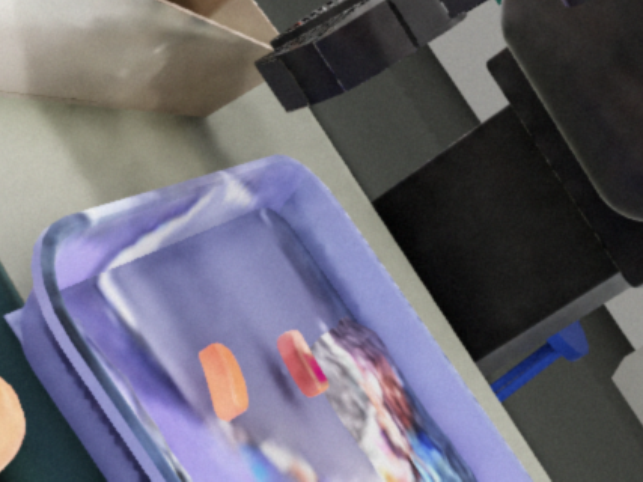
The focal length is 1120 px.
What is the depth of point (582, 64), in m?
0.629
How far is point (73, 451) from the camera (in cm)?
38.5
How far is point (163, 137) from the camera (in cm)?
59.4
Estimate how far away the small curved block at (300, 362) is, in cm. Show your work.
Real size ~ 3.3 cm
Edges: (283, 333), (319, 394)
Size in pixels = sqrt((319 - 283)**2 + (394 - 333)**2) = 71 px
Distance = focal length * real size / size in pixels = 1120 * 3.3 / 71 = 52.1 cm
